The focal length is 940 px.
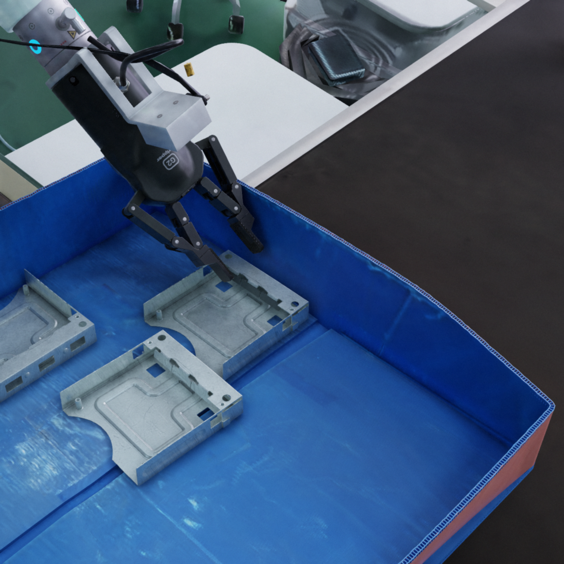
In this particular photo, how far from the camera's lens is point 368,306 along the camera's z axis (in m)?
0.869

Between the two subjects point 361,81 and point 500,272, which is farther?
point 361,81

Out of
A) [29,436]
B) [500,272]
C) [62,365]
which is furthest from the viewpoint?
[500,272]

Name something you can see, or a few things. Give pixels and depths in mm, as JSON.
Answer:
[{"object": "silver metal accessory", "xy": [159, 419], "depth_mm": 823}]

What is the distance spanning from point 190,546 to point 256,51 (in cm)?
112.0

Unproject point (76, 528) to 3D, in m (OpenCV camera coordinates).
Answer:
(-0.163, 0.196, 0.741)

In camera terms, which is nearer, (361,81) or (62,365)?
(62,365)

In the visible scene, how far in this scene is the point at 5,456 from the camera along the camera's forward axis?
2.612 feet

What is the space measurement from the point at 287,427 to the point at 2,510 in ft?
0.807

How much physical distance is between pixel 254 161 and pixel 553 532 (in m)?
0.816

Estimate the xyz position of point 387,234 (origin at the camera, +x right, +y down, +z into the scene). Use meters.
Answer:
(0.119, -0.054, 1.054)

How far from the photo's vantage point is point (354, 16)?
2663 mm

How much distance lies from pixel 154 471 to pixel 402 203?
1.543 ft

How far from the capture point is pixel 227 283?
959 mm

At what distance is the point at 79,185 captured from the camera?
0.955 m

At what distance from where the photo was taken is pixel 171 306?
36.59 inches

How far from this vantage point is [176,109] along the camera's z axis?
31.68 inches

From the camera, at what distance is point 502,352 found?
3.121ft
